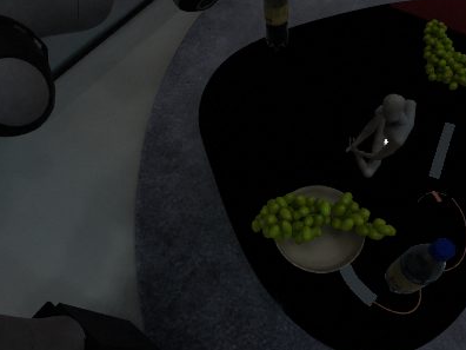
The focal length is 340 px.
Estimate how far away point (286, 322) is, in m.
1.040
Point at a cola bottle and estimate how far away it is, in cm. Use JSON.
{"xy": [275, 25], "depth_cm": 89.2}
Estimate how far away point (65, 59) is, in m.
1.560
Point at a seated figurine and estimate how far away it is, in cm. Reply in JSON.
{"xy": [392, 114], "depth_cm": 66.1}
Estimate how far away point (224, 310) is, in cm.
106.8
